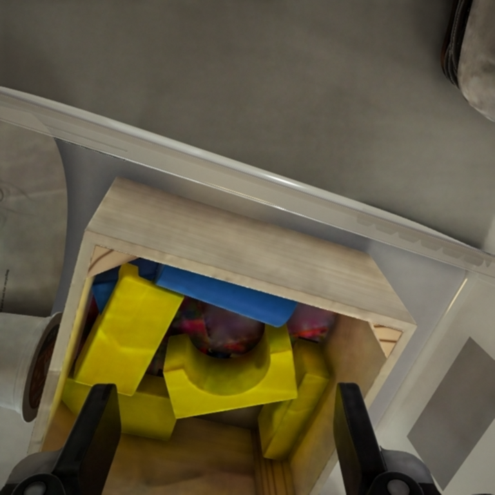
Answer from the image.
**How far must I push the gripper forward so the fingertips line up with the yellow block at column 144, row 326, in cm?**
~5.3 centimetres

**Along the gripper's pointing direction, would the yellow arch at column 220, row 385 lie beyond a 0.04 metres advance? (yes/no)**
yes

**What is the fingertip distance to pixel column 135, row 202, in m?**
~0.085 metres

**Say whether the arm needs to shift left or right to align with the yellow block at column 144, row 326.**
left

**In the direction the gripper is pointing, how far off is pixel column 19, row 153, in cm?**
~6.6 centimetres

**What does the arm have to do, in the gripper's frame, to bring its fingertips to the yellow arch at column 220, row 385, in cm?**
0.6 centimetres to the left, then 4.2 centimetres down, then 5.6 centimetres forward

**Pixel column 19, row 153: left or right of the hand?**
left

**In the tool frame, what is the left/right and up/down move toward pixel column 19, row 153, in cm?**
8.9 centimetres to the left, then 6.9 centimetres up

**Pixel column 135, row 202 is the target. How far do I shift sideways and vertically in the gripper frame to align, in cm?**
3.9 centimetres to the left, then 5.0 centimetres up

